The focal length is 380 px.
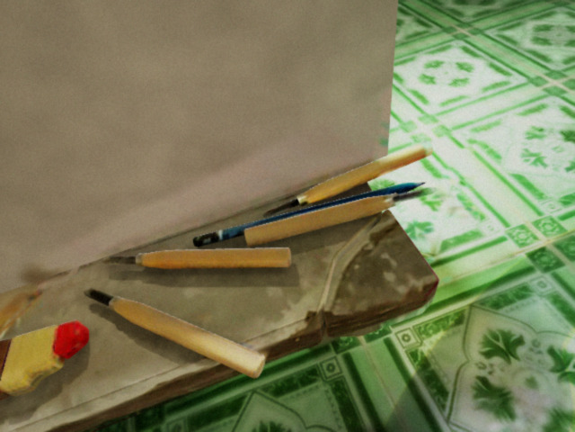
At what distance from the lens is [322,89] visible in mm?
236

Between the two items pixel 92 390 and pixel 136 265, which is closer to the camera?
pixel 92 390

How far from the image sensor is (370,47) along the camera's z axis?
0.23 m

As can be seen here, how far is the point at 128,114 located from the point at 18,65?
0.05 m

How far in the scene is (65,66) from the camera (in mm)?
181

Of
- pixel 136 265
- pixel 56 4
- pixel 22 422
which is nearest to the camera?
pixel 56 4

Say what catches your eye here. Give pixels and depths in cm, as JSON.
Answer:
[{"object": "tan chisel", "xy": [180, 257], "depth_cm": 24.9}]

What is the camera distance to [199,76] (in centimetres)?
20.6

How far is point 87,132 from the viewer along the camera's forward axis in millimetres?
207

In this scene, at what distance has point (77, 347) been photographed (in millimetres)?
226

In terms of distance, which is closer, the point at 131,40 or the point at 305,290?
the point at 131,40

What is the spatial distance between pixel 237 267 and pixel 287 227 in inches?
1.66

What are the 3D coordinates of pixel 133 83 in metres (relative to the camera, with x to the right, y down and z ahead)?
(-0.081, -0.069, 0.197)

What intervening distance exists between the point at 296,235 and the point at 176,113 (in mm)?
111

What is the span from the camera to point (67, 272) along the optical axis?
272 millimetres

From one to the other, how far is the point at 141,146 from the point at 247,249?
90 mm

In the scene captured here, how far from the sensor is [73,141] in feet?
0.68

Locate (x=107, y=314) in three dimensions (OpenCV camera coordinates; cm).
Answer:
(-11.7, 6.4, 24.3)
